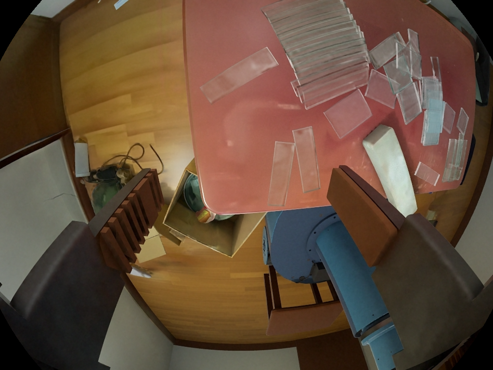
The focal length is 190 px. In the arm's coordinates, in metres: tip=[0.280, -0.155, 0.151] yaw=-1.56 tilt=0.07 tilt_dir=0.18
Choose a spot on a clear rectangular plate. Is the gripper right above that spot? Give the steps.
Clear rectangular plate: at (389, 49)
Where the gripper would land: (243, 125)
Offset right in the picture: about 0.203 m
Offset up in the picture: about 0.131 m
Picture right, in the arm's axes = (cos(yaw), sin(yaw)) = (cos(-1.56), sin(-1.56)) = (0.011, -1.000)
Picture up, in the arm's axes = (-sin(yaw), cos(yaw)) = (1.000, 0.011)
Move = offset right * picture right + offset up * picture up = 0.203 * (0.011, -1.000) + 0.131 * (1.000, 0.011) = (0.133, -0.202) m
New position = tip + move = (0.280, -0.155) + (0.133, -0.202) = (0.413, -0.357) m
Distance to move = sqrt(0.133^2 + (-0.202)^2) = 0.242 m
Lined up (within 0.02 m)? 0.242 >= 0.02, so no
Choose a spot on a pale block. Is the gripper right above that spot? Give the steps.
Pale block: at (395, 181)
Where the gripper would land: (243, 125)
Offset right in the picture: about 0.230 m
Offset up in the picture: about -0.063 m
Picture right, in the arm's axes = (cos(yaw), sin(yaw)) = (cos(-1.56), sin(-1.56)) = (0.011, -1.000)
Picture up, in the arm's axes = (-sin(yaw), cos(yaw)) = (1.000, 0.011)
Move = offset right * picture right + offset up * picture up = 0.230 * (0.011, -1.000) + (-0.063) * (1.000, 0.011) = (-0.060, -0.231) m
New position = tip + move = (0.280, -0.155) + (-0.060, -0.231) = (0.220, -0.386) m
Distance to move = sqrt((-0.060)^2 + (-0.231)^2) = 0.239 m
Lined up (within 0.02 m)? 0.239 >= 0.02, so no
